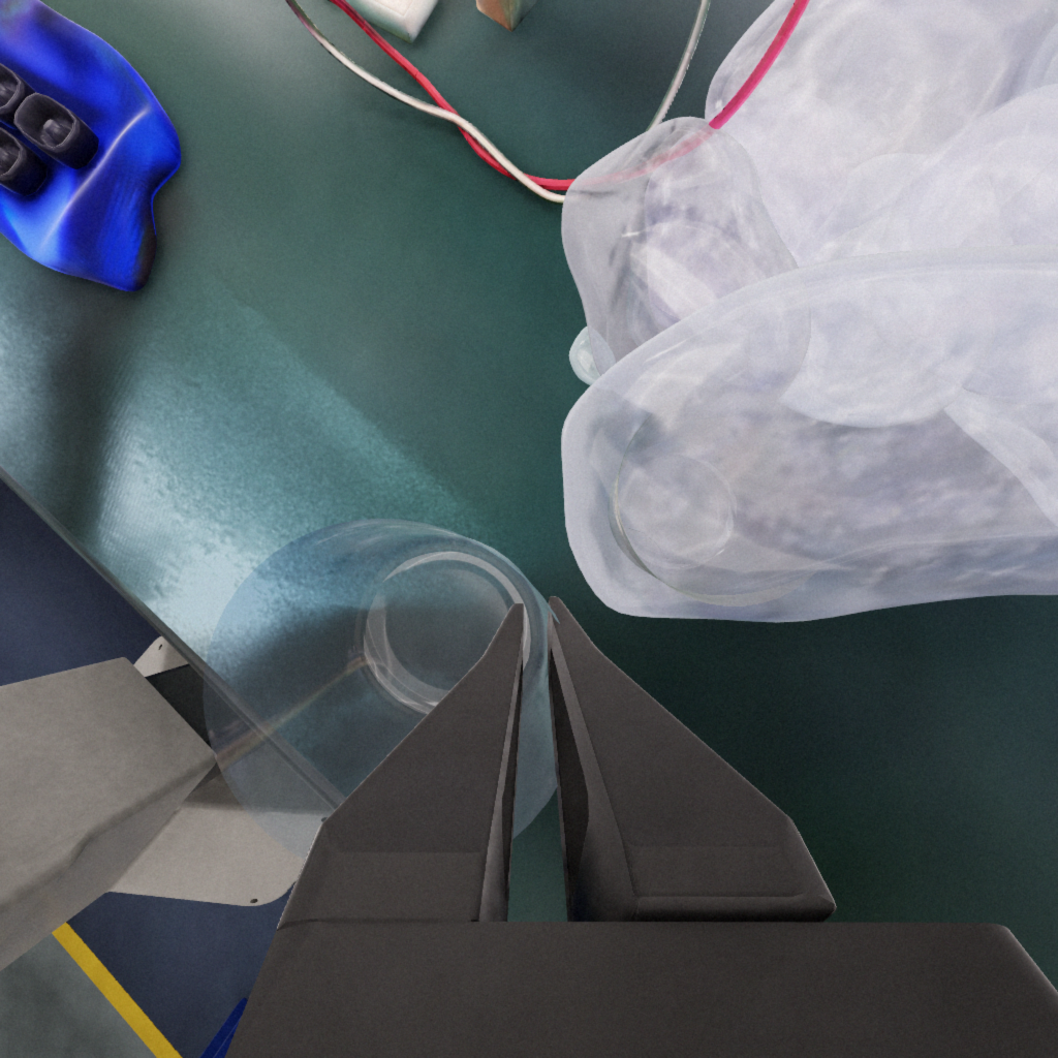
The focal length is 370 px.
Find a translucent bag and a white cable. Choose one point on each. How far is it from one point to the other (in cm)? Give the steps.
Translucent bag: pixel (681, 500), depth ≈ 15.3 cm
White cable: pixel (510, 167), depth ≈ 23.1 cm
Gap across the image ≈ 22.5 cm
Depth gap = 23.1 − 15.3 = 7.8 cm
Total distance = √(gap across the image² + depth gap²) = √(22.5² + 7.8²) = 23.8 cm
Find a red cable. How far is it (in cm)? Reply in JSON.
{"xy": [796, 11], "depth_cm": 14.3}
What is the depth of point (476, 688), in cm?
6.7
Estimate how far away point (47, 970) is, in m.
1.010
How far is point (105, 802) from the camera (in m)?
0.311
